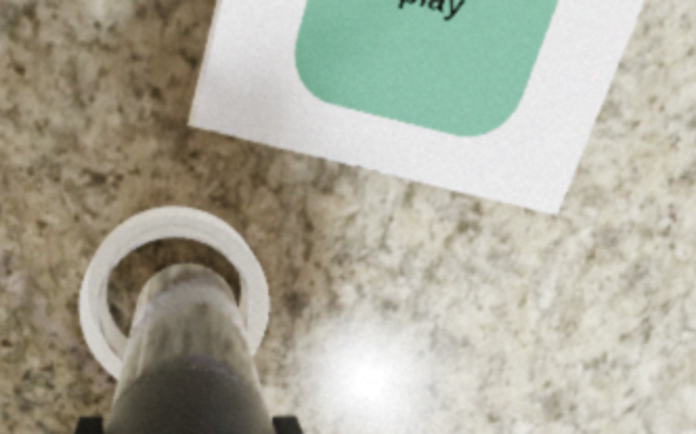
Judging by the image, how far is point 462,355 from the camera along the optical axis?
1.192 feet

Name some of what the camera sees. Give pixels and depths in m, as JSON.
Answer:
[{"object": "tape", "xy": [256, 300], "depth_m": 0.289}]

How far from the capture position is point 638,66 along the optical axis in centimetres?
36.3

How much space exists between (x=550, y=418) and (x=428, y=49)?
0.246 metres

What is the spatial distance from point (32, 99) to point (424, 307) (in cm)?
24.6

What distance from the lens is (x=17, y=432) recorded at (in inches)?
11.32

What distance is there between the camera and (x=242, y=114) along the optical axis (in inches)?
9.35

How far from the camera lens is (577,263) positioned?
37.4 centimetres

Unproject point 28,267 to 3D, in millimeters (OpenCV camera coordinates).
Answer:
(-177, 27, 277)

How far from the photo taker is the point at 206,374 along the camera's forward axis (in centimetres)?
15.3

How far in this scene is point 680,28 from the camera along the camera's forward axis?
0.366 m

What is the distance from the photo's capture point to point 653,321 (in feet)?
1.293

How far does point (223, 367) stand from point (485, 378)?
0.792 ft

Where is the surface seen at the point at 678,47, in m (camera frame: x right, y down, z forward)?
(0.154, -0.083, 0.368)
